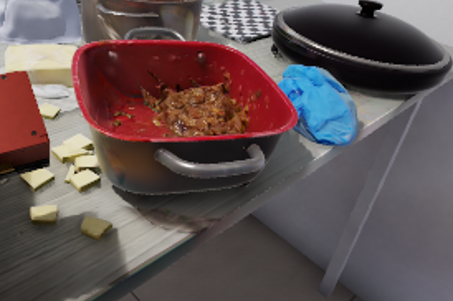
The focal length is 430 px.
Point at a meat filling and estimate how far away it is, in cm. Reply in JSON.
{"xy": [235, 126], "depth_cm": 58.9}
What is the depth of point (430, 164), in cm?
126.1
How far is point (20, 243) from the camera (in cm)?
40.8
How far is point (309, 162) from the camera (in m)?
0.59
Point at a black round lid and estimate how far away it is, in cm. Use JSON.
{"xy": [387, 35], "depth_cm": 82.4}
